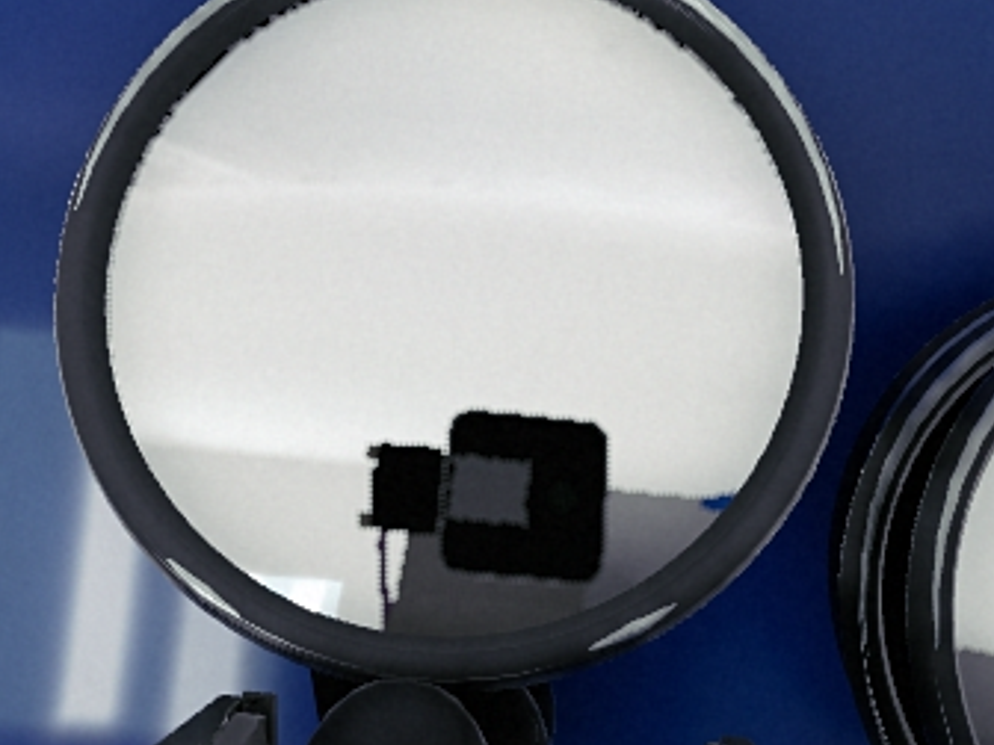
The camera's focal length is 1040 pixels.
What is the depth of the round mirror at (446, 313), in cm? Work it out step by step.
Actual size ≈ 7.9 cm
Edge pixels: (174, 585), (736, 24)
Apparent size = √((736 − 174)² + (585 − 24)²) = 794 px
Depth = focal length × actual size ÷ apparent size = 1040 × 7.9 ÷ 794 = 10.3 cm
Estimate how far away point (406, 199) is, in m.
0.11
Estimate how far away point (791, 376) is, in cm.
10.3
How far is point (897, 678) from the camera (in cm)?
11.9
